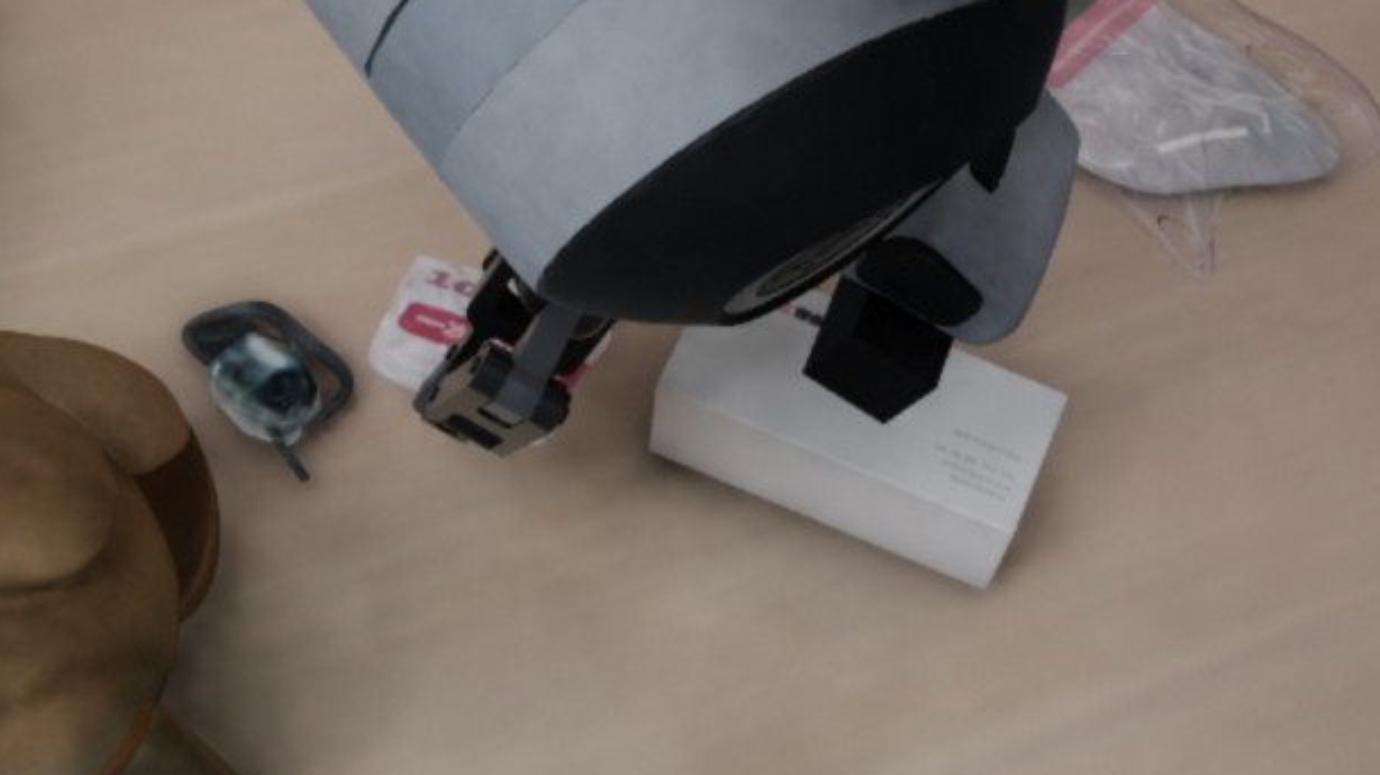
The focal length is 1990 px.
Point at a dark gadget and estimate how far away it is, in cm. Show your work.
Position in the image: (277, 406)
Edges: (199, 315), (324, 421)
Span in pixels = sqrt((324 - 199)^2 + (421 - 315)^2) = 164 px
True span: about 5.7 cm
Distance from the camera = focal length * true span / span in pixels = 1990 * 5.7 / 164 = 69.2 cm
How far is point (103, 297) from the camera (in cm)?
68.4
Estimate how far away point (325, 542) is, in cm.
66.1
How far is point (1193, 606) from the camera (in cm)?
70.7
